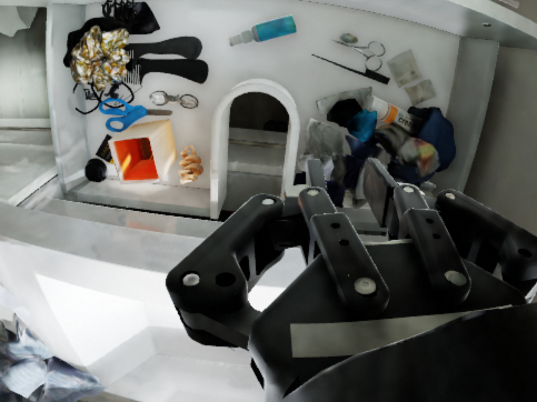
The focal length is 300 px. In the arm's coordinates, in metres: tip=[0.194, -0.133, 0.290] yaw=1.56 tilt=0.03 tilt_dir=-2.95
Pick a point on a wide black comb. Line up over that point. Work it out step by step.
Wide black comb: at (197, 74)
Going straight down, the gripper lands at: (303, 91)
Offset right in the image ≈ -0.161 m
Offset up in the image ≈ 0.035 m
Image right, in the arm's axes = (cos(yaw), sin(yaw)) = (cos(1.56), sin(1.56)) = (0.011, 1.000)
Image up, in the arm's axes = (-sin(yaw), cos(yaw)) = (-1.000, 0.011)
Move = offset right × image right + offset up × image up = -0.161 × (0.011, 1.000) + 0.035 × (-1.000, 0.011) = (-0.037, -0.161) m
Target = tip + move = (0.194, -0.133) + (-0.037, -0.161) = (0.157, -0.294) m
Length of the move = √((-0.037)² + (-0.161)²) = 0.165 m
Lined up before moving (within 0.02 m)? 0.165 ≥ 0.02, so no
